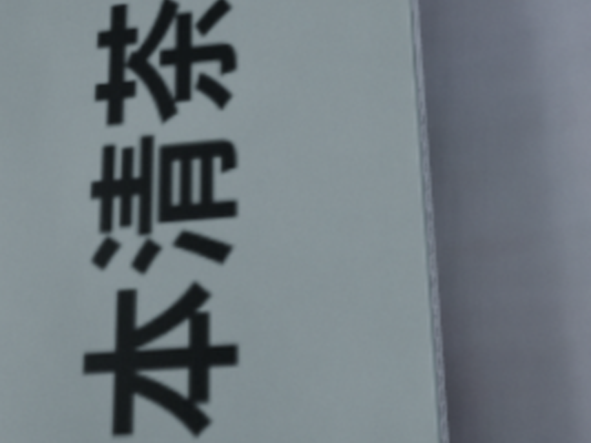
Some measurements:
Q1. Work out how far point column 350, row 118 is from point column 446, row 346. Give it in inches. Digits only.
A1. 1.1

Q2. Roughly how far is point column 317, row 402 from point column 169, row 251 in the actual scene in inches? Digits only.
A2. 0.8

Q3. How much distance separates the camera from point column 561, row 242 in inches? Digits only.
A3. 5.0

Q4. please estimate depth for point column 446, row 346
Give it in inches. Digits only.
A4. 4.9

